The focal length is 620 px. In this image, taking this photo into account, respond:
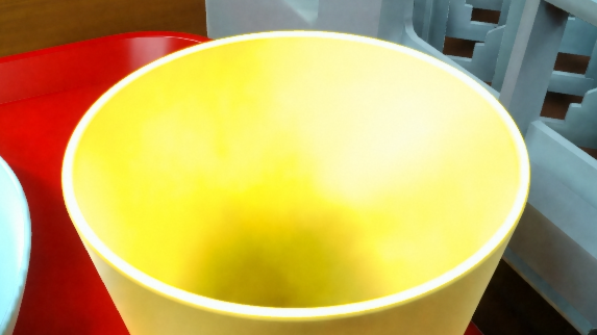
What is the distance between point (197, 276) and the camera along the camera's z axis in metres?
0.15

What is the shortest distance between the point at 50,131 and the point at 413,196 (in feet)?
0.55

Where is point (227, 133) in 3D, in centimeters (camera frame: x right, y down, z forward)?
(-1.6, -0.8, 14.2)

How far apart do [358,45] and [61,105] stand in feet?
0.57

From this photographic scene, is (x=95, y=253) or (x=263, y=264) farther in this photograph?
(x=263, y=264)

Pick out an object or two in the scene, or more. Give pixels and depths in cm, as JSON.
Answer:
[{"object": "yellow cup", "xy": [349, 175], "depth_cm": 15.0}]

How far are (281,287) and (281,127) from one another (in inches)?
2.00

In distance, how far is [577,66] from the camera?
0.30 meters

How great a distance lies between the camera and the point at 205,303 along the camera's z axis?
77mm

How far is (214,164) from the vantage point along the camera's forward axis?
14.4cm

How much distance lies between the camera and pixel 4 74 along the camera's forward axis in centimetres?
26.5

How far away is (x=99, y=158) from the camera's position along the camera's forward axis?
0.367 feet

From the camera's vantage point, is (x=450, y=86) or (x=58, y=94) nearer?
(x=450, y=86)

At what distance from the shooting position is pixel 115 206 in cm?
11.7

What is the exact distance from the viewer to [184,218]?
14.3 cm

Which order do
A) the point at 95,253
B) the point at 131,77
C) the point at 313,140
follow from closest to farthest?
the point at 95,253 → the point at 131,77 → the point at 313,140

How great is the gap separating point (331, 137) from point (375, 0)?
5.2cm

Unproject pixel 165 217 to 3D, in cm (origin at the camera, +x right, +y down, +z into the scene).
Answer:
(-3.0, 1.1, 13.7)
